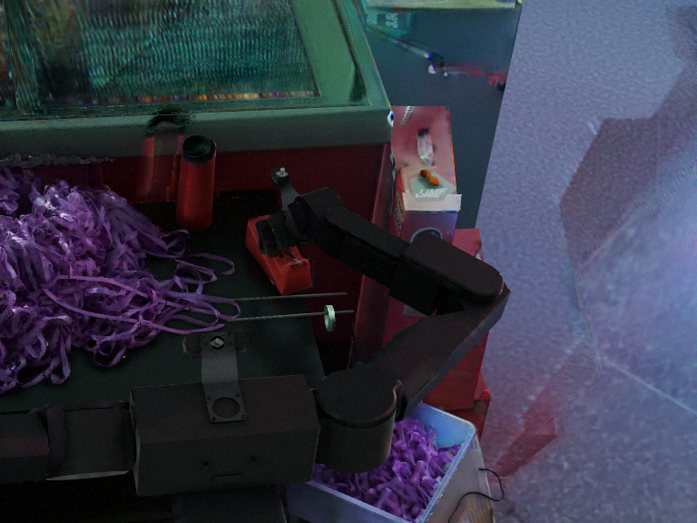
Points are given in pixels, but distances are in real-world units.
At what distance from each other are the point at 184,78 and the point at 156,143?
6.76 inches

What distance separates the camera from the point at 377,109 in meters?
3.396

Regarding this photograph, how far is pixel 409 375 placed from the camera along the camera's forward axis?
9.133 ft

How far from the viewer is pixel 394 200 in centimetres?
339.4

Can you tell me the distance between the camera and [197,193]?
3284mm

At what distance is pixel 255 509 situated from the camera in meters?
2.670

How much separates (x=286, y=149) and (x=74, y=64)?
1.390 feet

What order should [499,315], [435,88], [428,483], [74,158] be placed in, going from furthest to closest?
[435,88] > [428,483] > [74,158] > [499,315]

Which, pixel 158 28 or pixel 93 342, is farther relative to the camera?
pixel 158 28

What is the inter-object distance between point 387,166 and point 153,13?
1.807 feet

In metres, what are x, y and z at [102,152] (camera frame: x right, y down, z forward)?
(-0.441, -0.194, 3.296)

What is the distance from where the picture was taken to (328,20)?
141.19 inches

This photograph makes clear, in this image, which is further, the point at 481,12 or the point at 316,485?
the point at 481,12

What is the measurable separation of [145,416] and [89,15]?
45.41 inches

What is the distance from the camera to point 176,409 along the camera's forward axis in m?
2.639

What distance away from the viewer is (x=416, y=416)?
3.580m

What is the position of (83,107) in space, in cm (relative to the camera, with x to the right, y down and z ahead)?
(-47.5, -27.6, 330.5)
